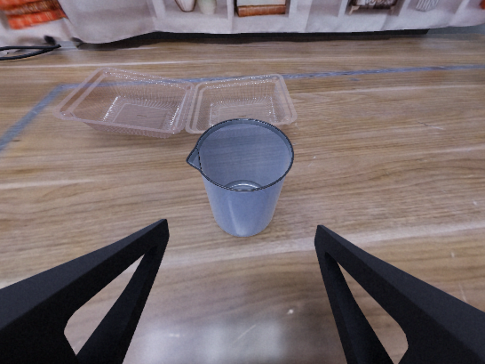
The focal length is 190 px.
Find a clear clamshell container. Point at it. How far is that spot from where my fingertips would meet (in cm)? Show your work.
Where the fingertips would meet: at (241, 231), depth ~ 11.2 cm
Clear clamshell container: at (104, 97), depth ~ 28.8 cm
Ahead = object depth - fingertip depth = 28.8 - 11.2 = 17.6 cm
Right of the fingertips ~ -21.7 cm
Down from the fingertips ~ -14.0 cm
Straight-line distance = sqrt(ahead**2 + right**2 + down**2) = sqrt(17.6**2 + (-21.7)**2 + (-14.0)**2) = 31.3 cm
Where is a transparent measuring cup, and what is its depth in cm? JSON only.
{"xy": [236, 187], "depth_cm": 22.5}
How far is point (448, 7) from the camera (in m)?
0.555
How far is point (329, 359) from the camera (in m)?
0.134
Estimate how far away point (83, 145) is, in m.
0.268
